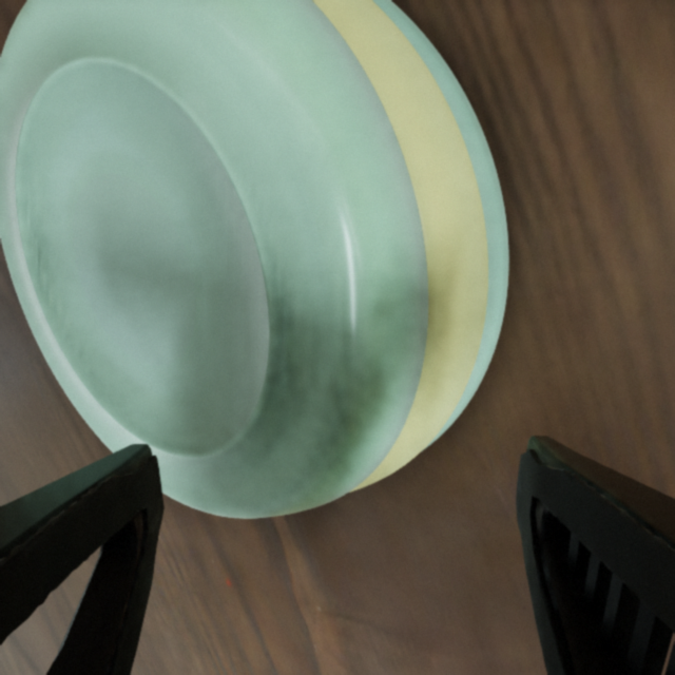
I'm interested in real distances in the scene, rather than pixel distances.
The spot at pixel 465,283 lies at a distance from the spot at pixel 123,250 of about 10.3 cm.
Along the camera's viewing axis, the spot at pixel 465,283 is 16.8 cm out.
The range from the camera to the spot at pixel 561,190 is 17.0 cm.
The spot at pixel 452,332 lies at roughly 17.1 cm from the camera.
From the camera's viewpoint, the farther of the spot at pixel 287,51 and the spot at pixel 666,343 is the spot at pixel 666,343.
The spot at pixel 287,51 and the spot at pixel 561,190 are 7.8 cm apart.
